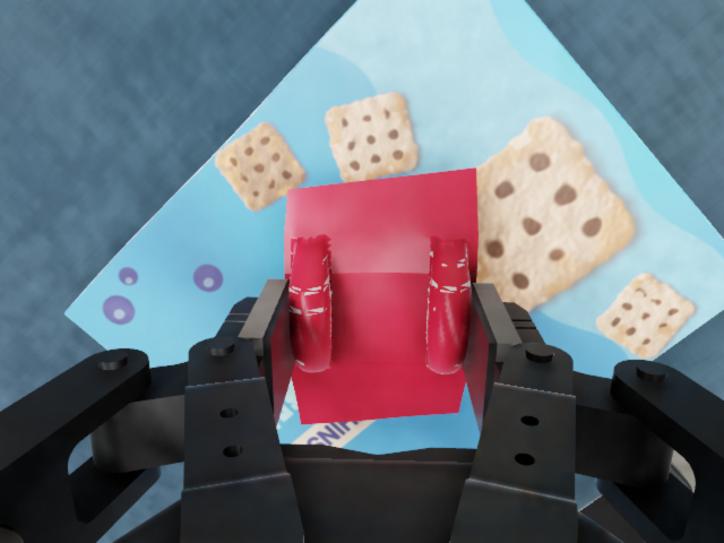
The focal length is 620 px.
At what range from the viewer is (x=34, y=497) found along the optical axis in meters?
0.088

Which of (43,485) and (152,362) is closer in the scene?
(43,485)

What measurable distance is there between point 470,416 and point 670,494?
0.094m

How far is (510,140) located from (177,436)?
11.4 centimetres

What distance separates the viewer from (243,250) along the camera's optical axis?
0.183 m

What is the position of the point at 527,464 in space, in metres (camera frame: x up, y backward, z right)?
(-0.025, -0.079, 0.021)

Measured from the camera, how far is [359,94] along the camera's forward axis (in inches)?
6.58

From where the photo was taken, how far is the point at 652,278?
181 mm

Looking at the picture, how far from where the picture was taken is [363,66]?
16.5 centimetres

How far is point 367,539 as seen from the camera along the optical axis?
73 mm

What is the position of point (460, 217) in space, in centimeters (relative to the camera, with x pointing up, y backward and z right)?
(1.3, -15.3, 2.4)

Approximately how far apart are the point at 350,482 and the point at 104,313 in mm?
135

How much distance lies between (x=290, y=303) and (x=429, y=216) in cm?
4.0

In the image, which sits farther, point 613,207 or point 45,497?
point 613,207

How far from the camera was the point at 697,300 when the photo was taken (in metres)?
0.182

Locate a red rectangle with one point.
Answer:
(382, 315)

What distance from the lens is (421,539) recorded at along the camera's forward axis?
0.238ft

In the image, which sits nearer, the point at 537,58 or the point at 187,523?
the point at 187,523
